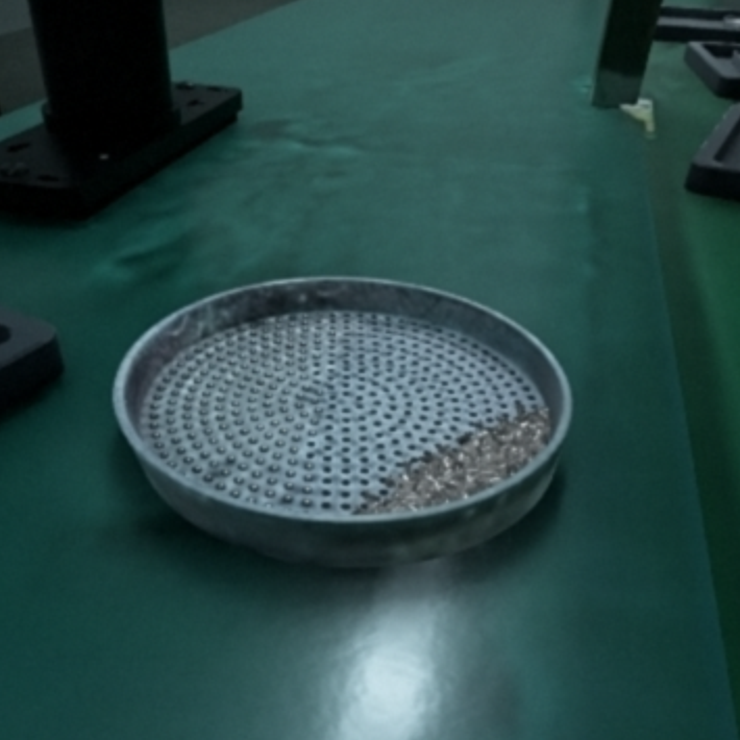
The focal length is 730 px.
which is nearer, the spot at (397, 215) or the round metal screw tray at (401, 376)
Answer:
The round metal screw tray at (401, 376).
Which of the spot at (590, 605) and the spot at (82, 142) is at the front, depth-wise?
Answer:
The spot at (590, 605).
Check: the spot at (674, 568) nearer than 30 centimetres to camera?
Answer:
Yes.
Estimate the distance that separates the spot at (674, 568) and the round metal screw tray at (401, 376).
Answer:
8.9 centimetres.
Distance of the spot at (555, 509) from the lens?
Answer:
17.7 centimetres.
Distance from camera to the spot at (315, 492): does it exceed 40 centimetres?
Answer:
No.
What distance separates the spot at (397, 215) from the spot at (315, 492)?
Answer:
20.3 centimetres.
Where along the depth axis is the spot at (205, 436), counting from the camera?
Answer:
18.4 centimetres.
